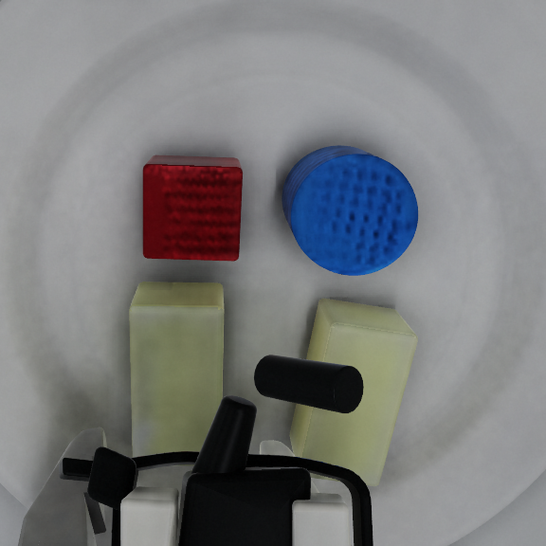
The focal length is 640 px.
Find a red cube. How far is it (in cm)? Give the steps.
Position in the image: (192, 215)
Endpoints: (143, 206), (240, 209)
Span in the image = √((240 - 143)² + (209 - 206)²) = 97 px
Physical span ≈ 2.0 cm
Distance from the camera = focal length × physical span / span in the image = 640 × 2.0 / 97 = 13.2 cm
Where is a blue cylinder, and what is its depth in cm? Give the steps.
Position in the image: (358, 194)
Endpoints: (321, 148), (381, 269)
Span in the image = √((381 - 321)² + (269 - 148)²) = 135 px
Physical span ≈ 3.0 cm
Distance from the camera = focal length × physical span / span in the image = 640 × 3.0 / 135 = 14.2 cm
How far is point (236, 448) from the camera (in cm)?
6.4
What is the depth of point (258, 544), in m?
0.06
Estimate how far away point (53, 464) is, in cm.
16.3
